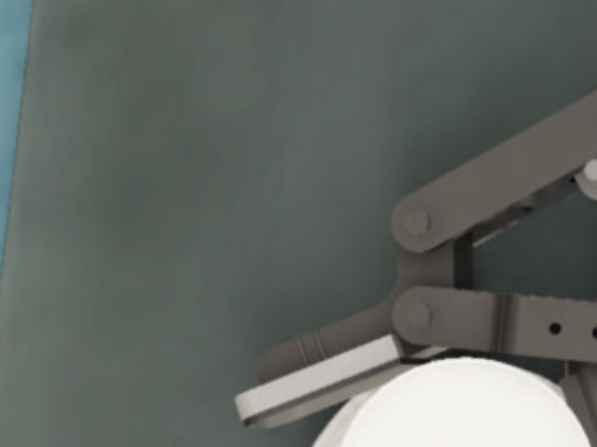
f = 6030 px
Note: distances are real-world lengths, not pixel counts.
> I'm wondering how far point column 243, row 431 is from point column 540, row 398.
0.10 m
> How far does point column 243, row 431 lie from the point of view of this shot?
1.30 m
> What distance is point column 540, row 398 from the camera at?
1.22 m
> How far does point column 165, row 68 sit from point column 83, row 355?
0.07 m
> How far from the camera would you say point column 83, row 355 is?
1.30 m
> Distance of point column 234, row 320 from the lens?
1.30 m
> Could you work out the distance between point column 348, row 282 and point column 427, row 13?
0.06 m
